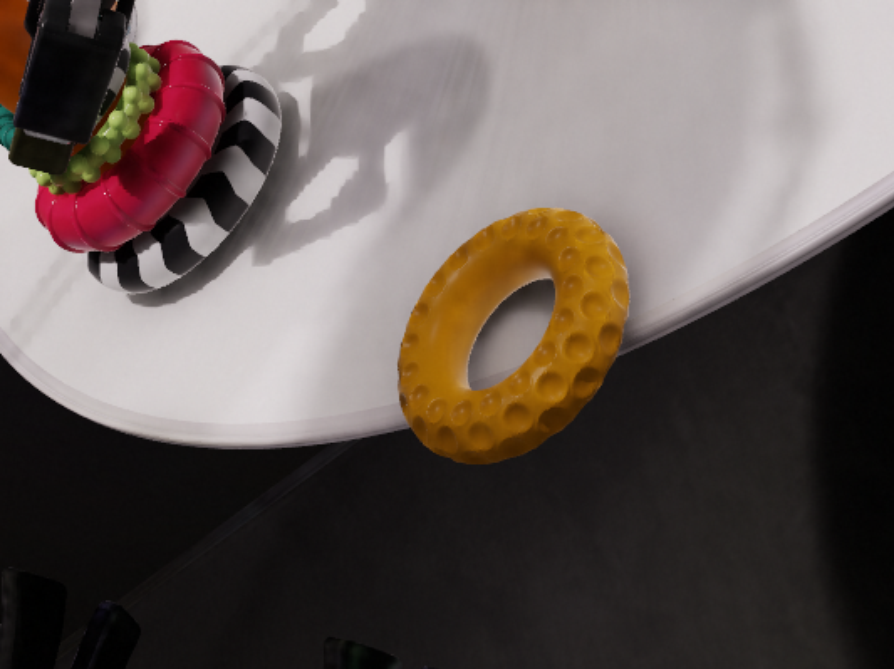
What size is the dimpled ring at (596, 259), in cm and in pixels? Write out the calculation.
Real size ≈ 8.7 cm
Edge pixels: (421, 442), (603, 230)
Apparent size = √((603 − 421)² + (442 − 230)²) = 279 px
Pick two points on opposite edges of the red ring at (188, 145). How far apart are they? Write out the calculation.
Real size ≈ 9.5 cm
Edge pixels: (67, 251), (209, 57)
Apparent size = √((209 − 67)² + (251 − 57)²) = 240 px
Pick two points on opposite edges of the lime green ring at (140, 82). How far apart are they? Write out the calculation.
Real size ≈ 6.6 cm
Edge pixels: (52, 193), (155, 59)
Apparent size = √((155 − 52)² + (193 − 59)²) = 169 px
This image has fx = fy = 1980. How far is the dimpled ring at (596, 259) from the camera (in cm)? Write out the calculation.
Distance from the camera = focal length × real size ÷ apparent size = 1980 × 8.7 ÷ 279 = 61.7 cm
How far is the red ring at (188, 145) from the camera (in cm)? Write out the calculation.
Distance from the camera = focal length × real size ÷ apparent size = 1980 × 9.5 ÷ 240 = 78.4 cm
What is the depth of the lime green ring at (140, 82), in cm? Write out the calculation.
Distance from the camera = focal length × real size ÷ apparent size = 1980 × 6.6 ÷ 169 = 77.3 cm
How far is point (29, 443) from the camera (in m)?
2.436
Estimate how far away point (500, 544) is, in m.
2.242
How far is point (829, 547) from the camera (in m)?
1.930
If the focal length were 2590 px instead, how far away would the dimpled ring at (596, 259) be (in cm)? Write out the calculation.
Distance from the camera = focal length × real size ÷ apparent size = 2590 × 8.7 ÷ 279 = 80.8 cm
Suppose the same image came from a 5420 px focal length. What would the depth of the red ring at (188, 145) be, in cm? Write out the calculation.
Distance from the camera = focal length × real size ÷ apparent size = 5420 × 9.5 ÷ 240 = 214.5 cm
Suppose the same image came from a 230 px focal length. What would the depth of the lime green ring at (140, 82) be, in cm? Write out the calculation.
Distance from the camera = focal length × real size ÷ apparent size = 230 × 6.6 ÷ 169 = 9.0 cm
